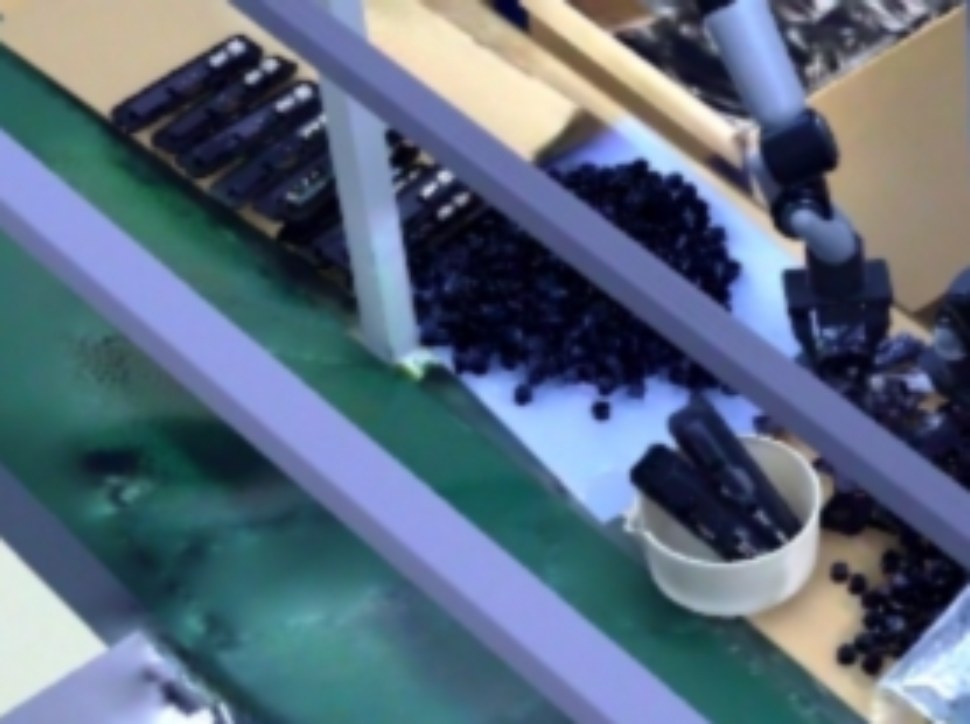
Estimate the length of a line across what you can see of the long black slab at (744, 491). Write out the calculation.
Real span: about 15.8 cm
Endpoints: (683, 409), (780, 538)
Span in the image = sqrt((780 - 683)^2 + (538 - 409)^2) = 161 px
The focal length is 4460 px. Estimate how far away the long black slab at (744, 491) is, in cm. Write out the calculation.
Distance = focal length * real span / span in the image = 4460 * 15.8 / 161 = 437.7 cm
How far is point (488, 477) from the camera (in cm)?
442.6
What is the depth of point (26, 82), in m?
4.925
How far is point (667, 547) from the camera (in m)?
4.332
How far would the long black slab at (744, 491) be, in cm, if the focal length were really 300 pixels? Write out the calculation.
Distance = focal length * real span / span in the image = 300 * 15.8 / 161 = 29.4 cm
